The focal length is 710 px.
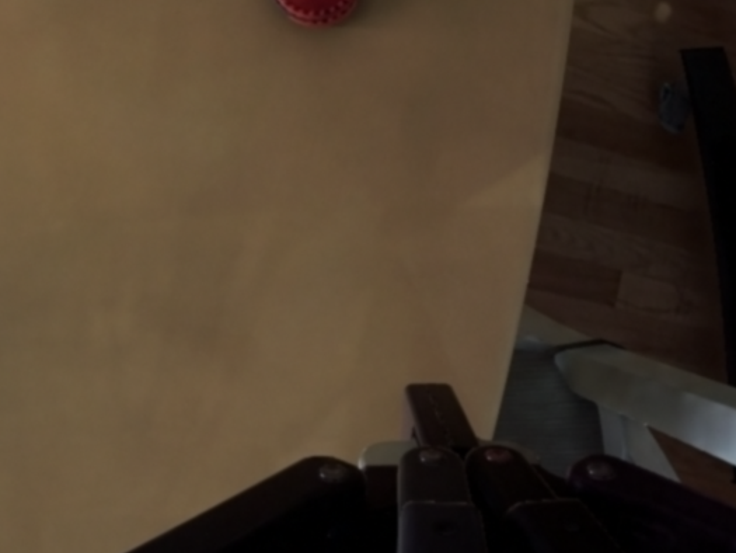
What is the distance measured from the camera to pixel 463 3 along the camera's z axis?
0.891ft

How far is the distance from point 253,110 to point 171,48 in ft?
0.142

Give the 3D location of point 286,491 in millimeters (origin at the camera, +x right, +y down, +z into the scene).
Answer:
(-13, 34, 109)

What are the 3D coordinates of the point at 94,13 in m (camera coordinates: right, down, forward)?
(-0.111, -0.114, 0.269)

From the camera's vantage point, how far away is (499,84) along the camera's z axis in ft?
0.898

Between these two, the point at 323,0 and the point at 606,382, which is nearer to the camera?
the point at 323,0

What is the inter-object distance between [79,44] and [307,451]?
0.642 ft

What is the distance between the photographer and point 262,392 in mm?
279

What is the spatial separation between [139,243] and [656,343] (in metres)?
0.935

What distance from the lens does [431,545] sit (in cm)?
8.9

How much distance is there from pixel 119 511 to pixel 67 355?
0.072 metres

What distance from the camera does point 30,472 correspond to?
28.0cm

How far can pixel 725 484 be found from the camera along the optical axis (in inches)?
41.26

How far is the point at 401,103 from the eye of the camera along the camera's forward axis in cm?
27.4

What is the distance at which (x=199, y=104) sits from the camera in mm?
273

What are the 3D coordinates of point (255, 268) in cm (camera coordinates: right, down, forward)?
(-4.4, -0.3, 27.7)

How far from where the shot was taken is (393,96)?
274 mm

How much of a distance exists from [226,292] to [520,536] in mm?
198

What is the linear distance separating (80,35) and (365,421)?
0.656 ft
